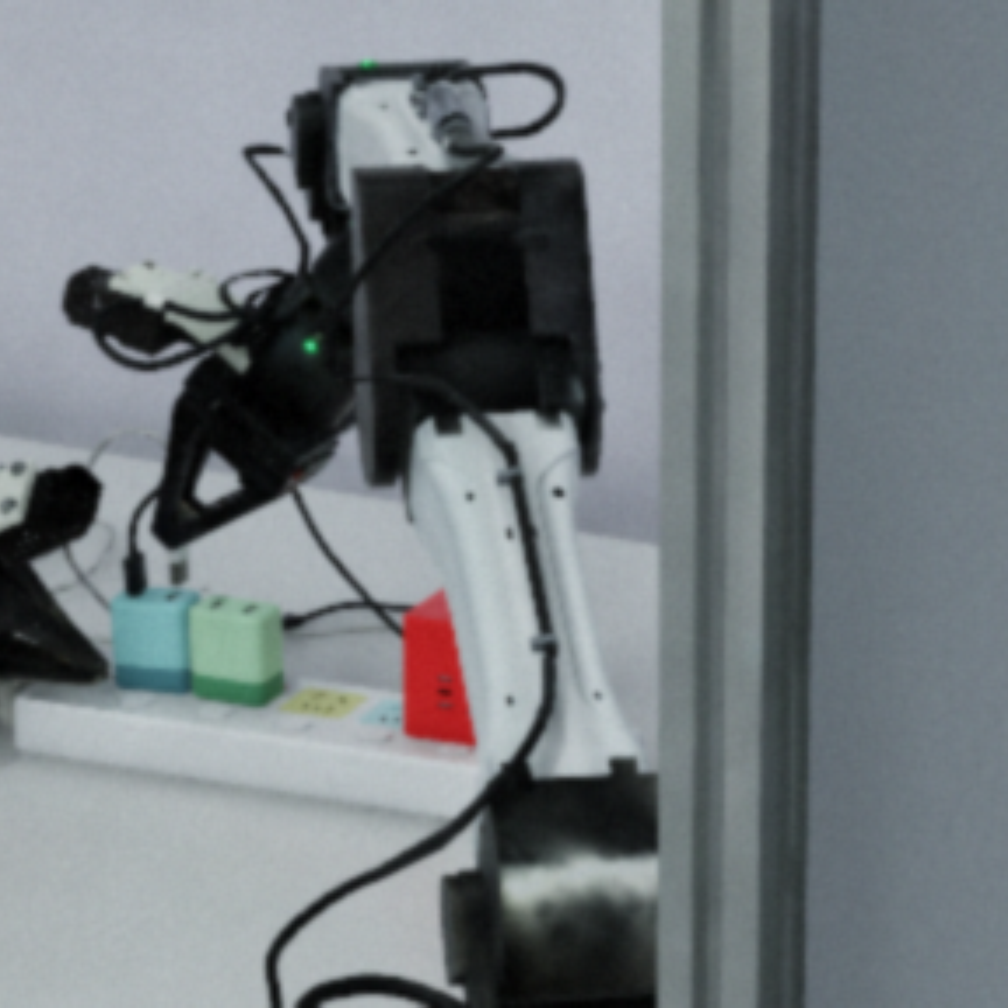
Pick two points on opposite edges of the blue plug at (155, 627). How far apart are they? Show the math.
True size ~ 5.0 cm
Edges: (155, 588), (155, 692)
Size in the image = 692 - 588 = 104 px
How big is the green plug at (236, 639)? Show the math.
True size ~ 5.0 cm
Edges: (236, 599), (236, 703)
Size in the image = 703 - 599 = 104 px
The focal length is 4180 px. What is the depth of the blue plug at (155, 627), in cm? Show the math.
Distance from the camera = focal length * true size / size in the image = 4180 * 5.0 / 104 = 201.0 cm
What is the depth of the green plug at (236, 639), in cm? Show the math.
Distance from the camera = focal length * true size / size in the image = 4180 * 5.0 / 104 = 201.0 cm
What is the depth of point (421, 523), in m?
1.623
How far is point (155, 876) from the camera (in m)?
1.866
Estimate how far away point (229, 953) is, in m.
1.785
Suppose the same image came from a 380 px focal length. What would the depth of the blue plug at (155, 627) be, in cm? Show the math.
Distance from the camera = focal length * true size / size in the image = 380 * 5.0 / 104 = 18.3 cm
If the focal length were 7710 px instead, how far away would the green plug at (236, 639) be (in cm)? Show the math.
Distance from the camera = focal length * true size / size in the image = 7710 * 5.0 / 104 = 370.7 cm
